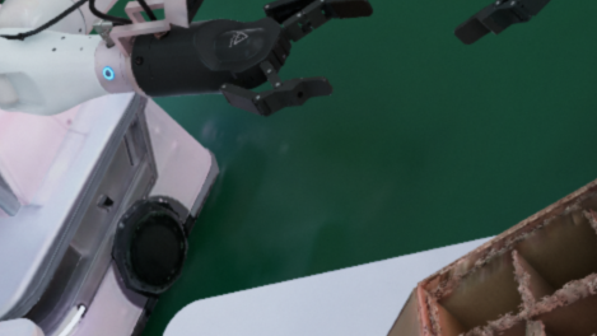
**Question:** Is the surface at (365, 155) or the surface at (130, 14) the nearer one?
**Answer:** the surface at (130, 14)

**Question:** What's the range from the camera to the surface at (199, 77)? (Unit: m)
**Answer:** 2.24 m

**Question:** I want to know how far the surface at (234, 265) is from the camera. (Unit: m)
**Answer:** 3.84 m

